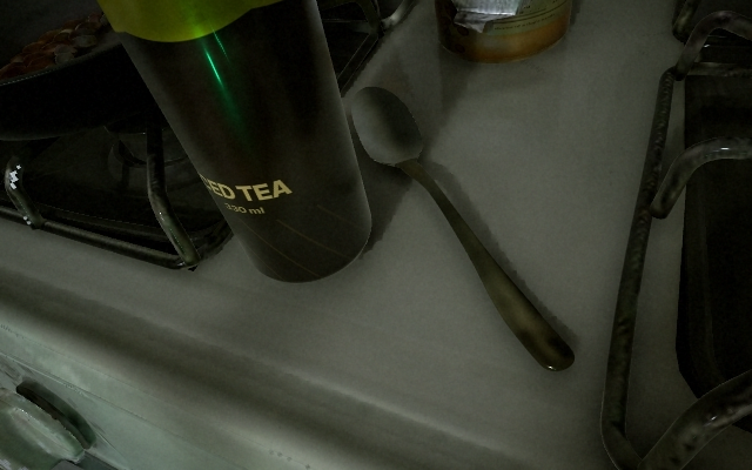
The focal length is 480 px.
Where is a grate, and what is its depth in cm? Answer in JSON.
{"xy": [173, 262], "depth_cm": 21.7}
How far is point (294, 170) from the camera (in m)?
0.152
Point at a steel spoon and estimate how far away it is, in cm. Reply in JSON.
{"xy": [391, 142], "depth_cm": 24.9}
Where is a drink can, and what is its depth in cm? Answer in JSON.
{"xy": [229, 108], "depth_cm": 13.2}
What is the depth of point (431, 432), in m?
0.150
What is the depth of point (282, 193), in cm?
15.7
